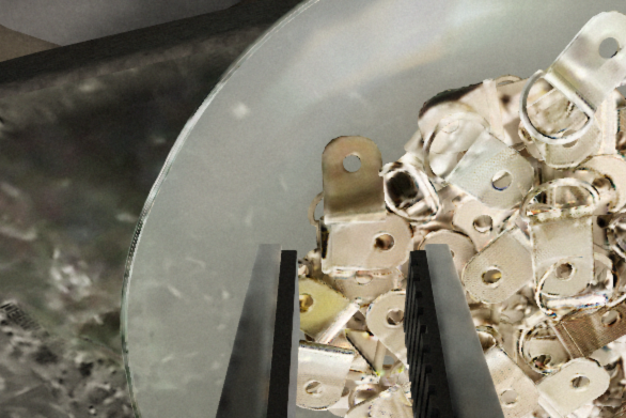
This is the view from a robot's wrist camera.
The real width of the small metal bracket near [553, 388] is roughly 2 centimetres.
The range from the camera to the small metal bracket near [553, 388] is 17 centimetres.
